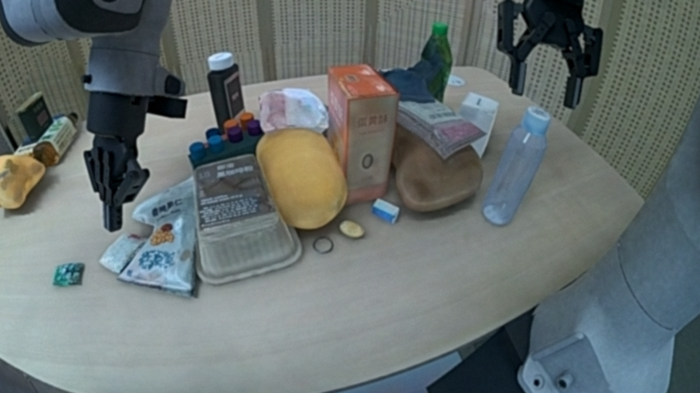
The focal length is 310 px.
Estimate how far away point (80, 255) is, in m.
0.365
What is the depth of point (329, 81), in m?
0.401
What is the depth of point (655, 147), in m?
0.598
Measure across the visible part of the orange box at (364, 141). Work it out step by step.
Real span ≈ 18.6 cm
Opposite edges: (363, 64), (365, 200)
Apparent span = √((365 - 363)² + (200 - 64)²) = 136 px
